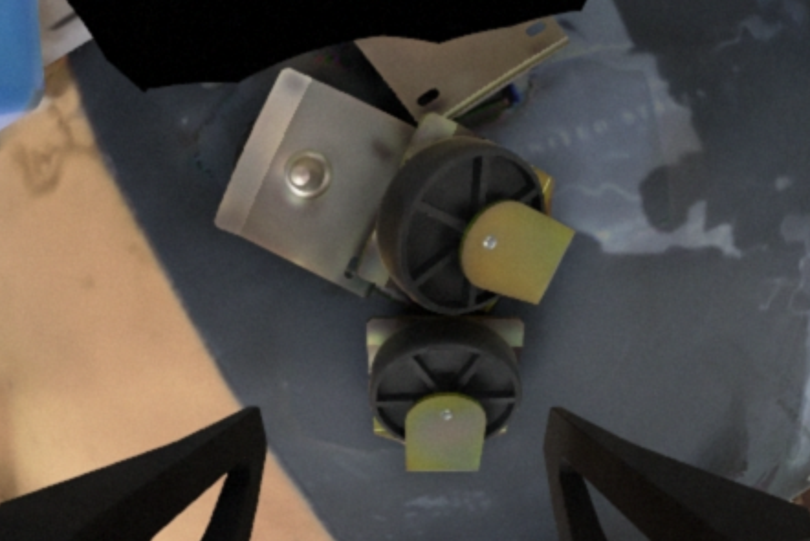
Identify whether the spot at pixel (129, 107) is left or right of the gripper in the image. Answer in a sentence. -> In this image, the spot at pixel (129, 107) sits on the gripper's left.
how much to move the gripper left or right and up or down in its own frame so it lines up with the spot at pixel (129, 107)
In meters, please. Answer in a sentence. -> To center the spot at pixel (129, 107) on the tool axis, the gripper moves 0.101 m left and 0.088 m up.
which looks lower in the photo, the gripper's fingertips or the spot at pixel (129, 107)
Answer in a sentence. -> In the photo, the gripper's fingertips appear lower than the spot at pixel (129, 107).
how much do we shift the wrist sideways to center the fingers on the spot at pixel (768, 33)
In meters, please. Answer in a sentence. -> To line the gripper up with the spot at pixel (768, 33), it needs to move 0.141 m right.
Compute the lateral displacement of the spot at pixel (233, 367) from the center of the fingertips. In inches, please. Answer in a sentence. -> The lateral move that lines the hand up with the spot at pixel (233, 367) is 2.6 in left.
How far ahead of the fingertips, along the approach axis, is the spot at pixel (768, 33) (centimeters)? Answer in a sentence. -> For the fingertips to be even with the spot at pixel (768, 33), the arm must advance 6.5 cm.
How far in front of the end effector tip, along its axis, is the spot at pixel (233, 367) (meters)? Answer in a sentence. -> The forward offset of the spot at pixel (233, 367) from the gripper's fingertips along the gripper's axis is 0.053 m.
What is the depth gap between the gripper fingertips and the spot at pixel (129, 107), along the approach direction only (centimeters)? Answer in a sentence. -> Projected onto the approach axis, the distance from the fingertips to the spot at pixel (129, 107) comes to 6.4 cm.
